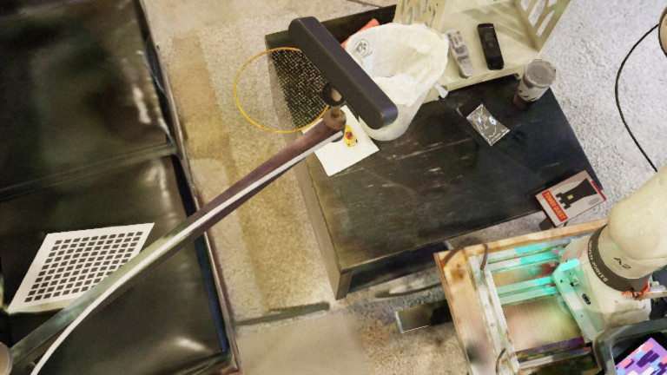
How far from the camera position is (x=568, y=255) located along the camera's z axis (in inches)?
48.31

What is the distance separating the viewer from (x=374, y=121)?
0.68 metres

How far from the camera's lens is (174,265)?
5.253 feet

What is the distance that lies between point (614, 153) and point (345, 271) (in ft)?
3.94

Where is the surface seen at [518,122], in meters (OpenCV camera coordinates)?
(0.558, -0.195, 1.788)

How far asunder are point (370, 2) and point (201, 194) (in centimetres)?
105.6

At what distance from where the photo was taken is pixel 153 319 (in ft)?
5.07

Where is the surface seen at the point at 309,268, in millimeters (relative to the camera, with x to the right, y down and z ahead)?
(-80, 273, 2001)

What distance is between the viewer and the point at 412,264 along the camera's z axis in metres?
2.01

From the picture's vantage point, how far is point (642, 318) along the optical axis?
3.775 ft

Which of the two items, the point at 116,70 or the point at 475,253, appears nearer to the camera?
the point at 475,253

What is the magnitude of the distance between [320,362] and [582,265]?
0.98 metres

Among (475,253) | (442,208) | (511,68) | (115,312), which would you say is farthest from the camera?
(511,68)

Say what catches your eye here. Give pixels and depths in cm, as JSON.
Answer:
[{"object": "plastic cup", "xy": [540, 75], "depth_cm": 167.0}, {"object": "white paper napkin", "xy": [333, 155], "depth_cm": 172.0}, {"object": "plastic storage box", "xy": [612, 341], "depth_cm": 98.3}, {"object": "black remote", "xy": [491, 52], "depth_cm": 175.3}, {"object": "tower quest box", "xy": [566, 198], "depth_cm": 168.3}]

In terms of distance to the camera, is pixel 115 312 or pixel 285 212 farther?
pixel 285 212

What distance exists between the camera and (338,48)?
2.332ft

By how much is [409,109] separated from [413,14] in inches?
11.23

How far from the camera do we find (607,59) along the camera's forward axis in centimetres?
235.7
